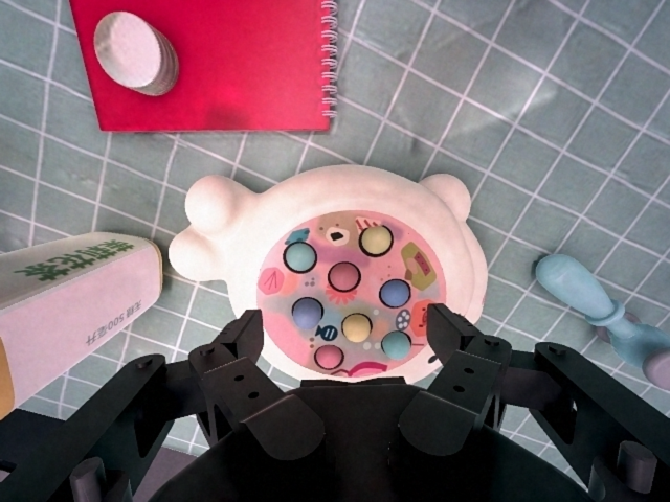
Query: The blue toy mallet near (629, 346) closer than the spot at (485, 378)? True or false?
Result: False
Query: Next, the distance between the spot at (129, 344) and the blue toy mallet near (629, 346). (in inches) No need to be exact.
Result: Roughly 18 in
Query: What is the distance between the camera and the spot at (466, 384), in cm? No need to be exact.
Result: Roughly 7 cm
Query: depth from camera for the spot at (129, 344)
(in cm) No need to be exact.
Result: Roughly 27 cm
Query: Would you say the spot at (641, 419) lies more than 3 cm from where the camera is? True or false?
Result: True
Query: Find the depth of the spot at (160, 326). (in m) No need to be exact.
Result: Roughly 0.27 m
